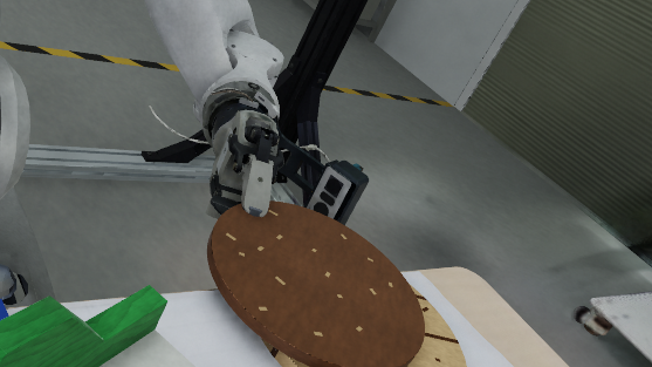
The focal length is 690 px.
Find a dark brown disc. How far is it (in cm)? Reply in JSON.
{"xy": [342, 327], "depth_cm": 46.6}
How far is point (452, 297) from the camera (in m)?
0.630
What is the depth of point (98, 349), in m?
0.276
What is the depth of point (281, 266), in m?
0.497
